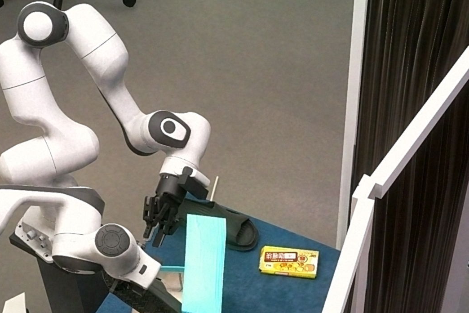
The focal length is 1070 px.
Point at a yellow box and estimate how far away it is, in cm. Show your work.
Position in the image: (295, 267)
Edges: (260, 259), (317, 264)
Span in pixels = √((317 − 260)² + (264 − 259)²) = 57 px
Real span ≈ 15.2 cm
Distance = focal length × real span ÷ span in pixels = 1070 × 15.2 ÷ 57 = 285.3 cm
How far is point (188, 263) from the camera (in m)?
2.467
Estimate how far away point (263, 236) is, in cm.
290.3
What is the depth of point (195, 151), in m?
2.673
